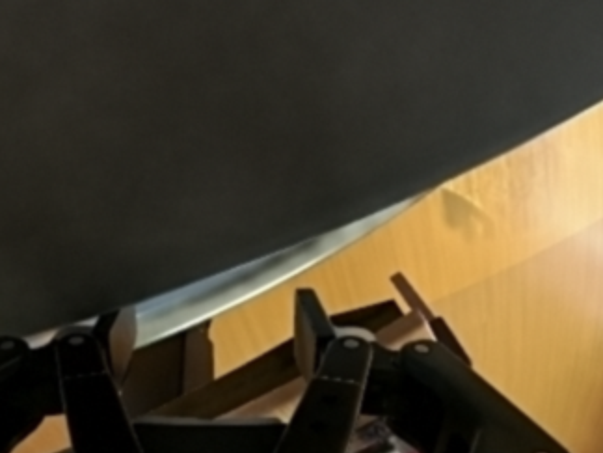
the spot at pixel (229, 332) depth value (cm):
112.1
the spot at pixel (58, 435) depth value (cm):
120.2
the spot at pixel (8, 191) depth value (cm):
9.8
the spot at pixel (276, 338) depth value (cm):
115.0
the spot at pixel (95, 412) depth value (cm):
7.0
